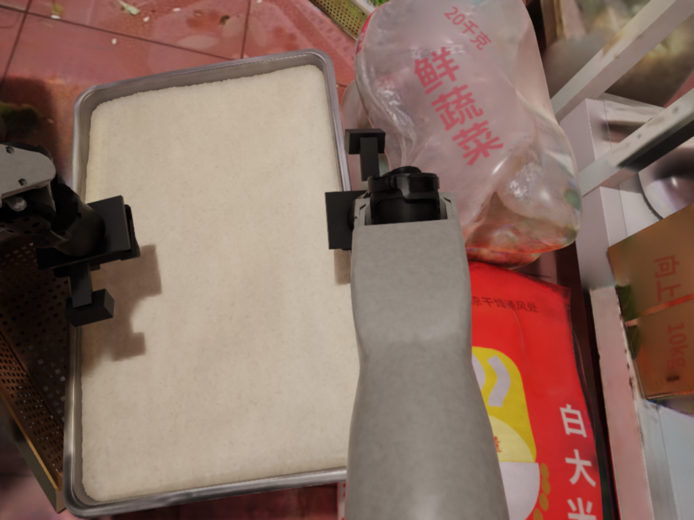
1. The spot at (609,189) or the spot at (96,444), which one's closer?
The spot at (96,444).
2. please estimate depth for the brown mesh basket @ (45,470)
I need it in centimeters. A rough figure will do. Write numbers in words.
Sixty-eight centimetres.
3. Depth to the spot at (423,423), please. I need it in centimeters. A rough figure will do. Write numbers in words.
Thirty-four centimetres.
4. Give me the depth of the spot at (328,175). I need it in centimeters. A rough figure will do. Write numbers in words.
Seventy-six centimetres.
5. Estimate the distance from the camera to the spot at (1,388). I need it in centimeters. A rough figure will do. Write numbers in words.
Seventy-one centimetres.
